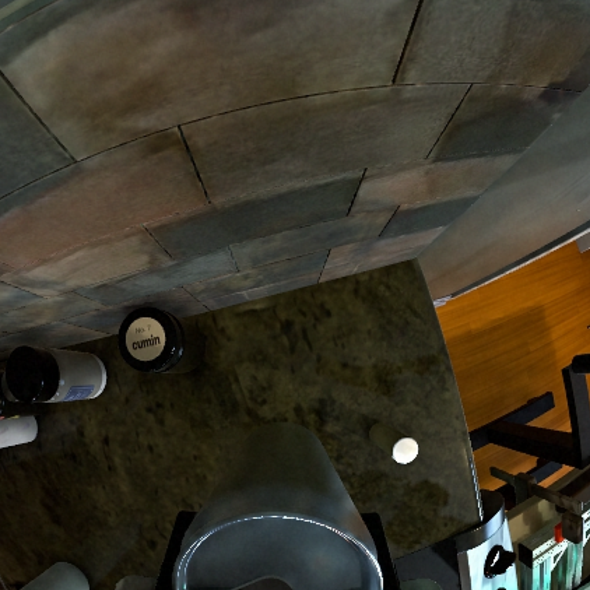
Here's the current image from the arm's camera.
Tell me whether the jaws would still fall short of the dark jar at 189,344 once pushed 3 inches along their axis. Write 1 for yes and 0 for no. 1
Tell me whether the jaws would still fall short of the white cylindrical shaker at 25,425 once pushed 10 inches along their axis. Write 1 for yes and 0 for no. 0
how far left or right do the fingers have to go to be in line with the white cylindrical shaker at 25,425
Measure in inches. 10.8 left
Please say if the dark jar at 189,344 is on the left or right of the tool. left
